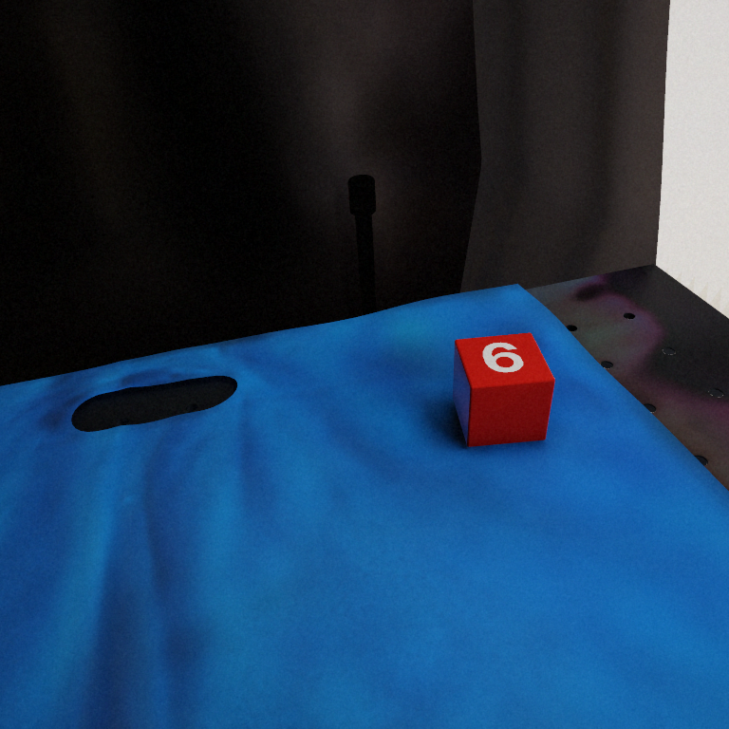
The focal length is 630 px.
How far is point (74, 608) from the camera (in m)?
0.200
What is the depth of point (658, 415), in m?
0.249
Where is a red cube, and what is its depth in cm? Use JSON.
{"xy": [496, 388], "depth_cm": 22.2}
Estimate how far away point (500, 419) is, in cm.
23.1
